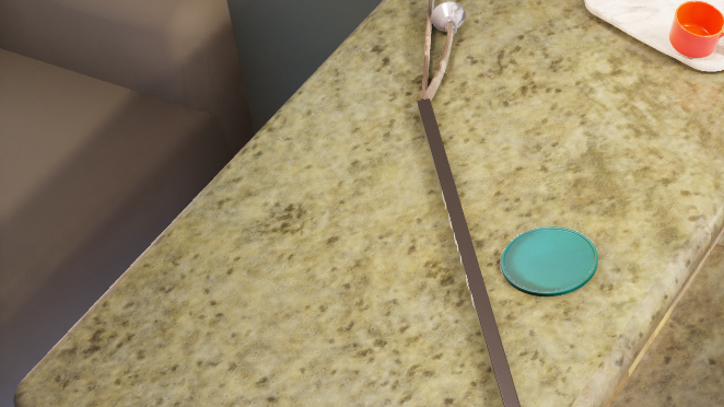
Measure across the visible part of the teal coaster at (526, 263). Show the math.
Physical size ≈ 9.2 cm
Edges: (500, 261), (598, 261)
Apparent size = 598 - 500 = 98 px
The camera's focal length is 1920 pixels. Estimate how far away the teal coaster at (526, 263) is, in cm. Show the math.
Distance from the camera = focal length * physical size / apparent size = 1920 * 9.2 / 98 = 180.2 cm
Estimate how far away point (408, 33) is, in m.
2.094
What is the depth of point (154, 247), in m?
1.875
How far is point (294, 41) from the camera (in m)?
3.125
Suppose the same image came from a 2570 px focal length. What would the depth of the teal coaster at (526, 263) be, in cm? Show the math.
Distance from the camera = focal length * physical size / apparent size = 2570 * 9.2 / 98 = 241.3 cm
